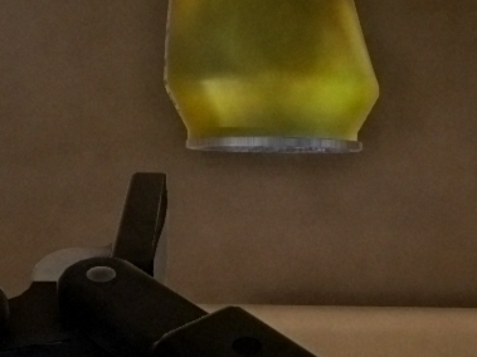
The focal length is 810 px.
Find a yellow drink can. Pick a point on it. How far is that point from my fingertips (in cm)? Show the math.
Where the fingertips would meet: pixel (374, 195), depth ~ 17.2 cm
Yellow drink can: pixel (308, 64), depth ~ 22.1 cm
Forward = object depth - fingertip depth = 22.1 - 17.2 = 4.9 cm
Right of the fingertips ~ -1.0 cm
Down from the fingertips ~ -3.6 cm
Total distance = sqrt(forward**2 + right**2 + down**2) = sqrt(4.9**2 + (-1.0)**2 + (-3.6)**2) = 6.2 cm
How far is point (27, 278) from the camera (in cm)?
27.9
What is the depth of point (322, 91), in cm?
22.2
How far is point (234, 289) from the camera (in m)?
0.284
